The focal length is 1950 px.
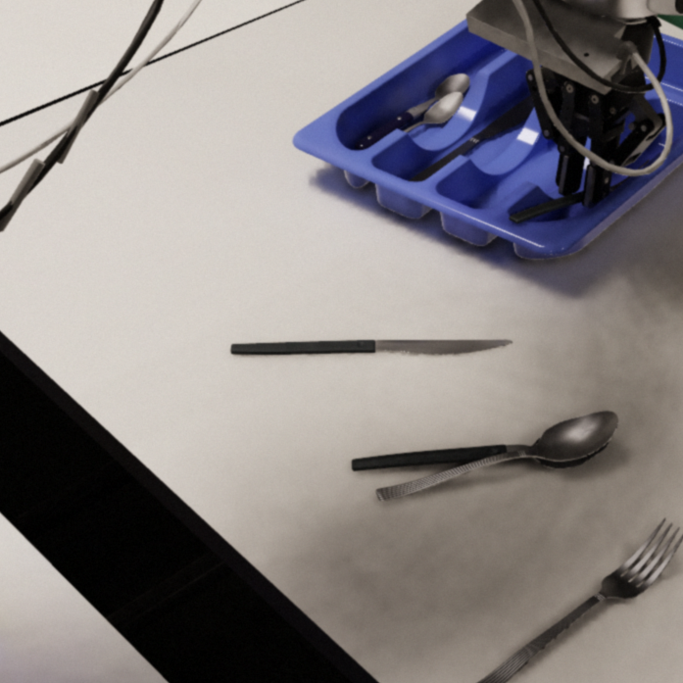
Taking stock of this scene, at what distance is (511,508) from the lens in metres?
1.377

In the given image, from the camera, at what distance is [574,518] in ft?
4.482

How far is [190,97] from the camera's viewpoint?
5.972ft

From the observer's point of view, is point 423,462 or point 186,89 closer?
point 423,462

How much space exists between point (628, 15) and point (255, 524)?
1.592ft

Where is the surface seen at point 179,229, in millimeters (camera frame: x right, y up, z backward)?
(-137, 95, -1654)

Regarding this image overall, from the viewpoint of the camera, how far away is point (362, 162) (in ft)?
5.394

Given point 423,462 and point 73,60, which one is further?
point 73,60

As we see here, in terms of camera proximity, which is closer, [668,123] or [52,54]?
[668,123]

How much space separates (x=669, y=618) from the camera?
1.291 m

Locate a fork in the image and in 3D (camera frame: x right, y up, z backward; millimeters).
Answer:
(618, 588), at (185, -165, -1310)

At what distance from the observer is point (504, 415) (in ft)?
4.768

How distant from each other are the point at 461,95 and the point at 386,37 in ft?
0.502

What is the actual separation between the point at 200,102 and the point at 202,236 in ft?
0.705

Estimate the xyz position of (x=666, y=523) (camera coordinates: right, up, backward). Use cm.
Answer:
(22.5, -12.6, -135.9)

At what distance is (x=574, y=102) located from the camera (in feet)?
5.151

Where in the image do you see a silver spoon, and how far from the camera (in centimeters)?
(585, 441), 141.0 centimeters

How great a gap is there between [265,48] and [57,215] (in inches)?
12.62

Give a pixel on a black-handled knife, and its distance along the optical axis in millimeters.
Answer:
(308, 349), 1517 millimeters

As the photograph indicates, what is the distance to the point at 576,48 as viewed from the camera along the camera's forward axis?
1459mm
